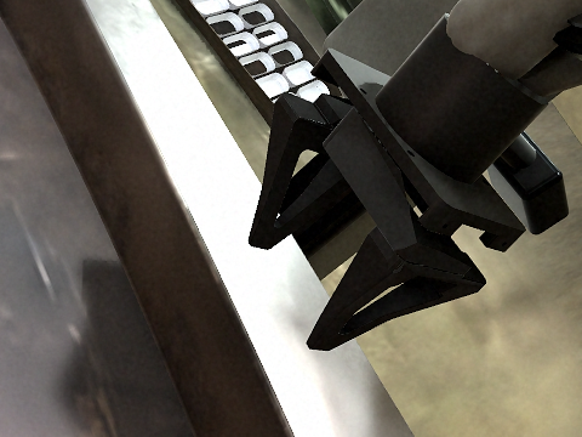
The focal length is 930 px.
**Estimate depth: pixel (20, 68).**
0.537m

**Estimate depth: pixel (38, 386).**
0.436m

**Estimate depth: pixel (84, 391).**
0.450m

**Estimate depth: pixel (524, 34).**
0.342m

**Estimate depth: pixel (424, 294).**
0.408m

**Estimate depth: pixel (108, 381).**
0.461m

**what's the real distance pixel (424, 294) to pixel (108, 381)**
0.164m

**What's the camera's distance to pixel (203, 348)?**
0.472m

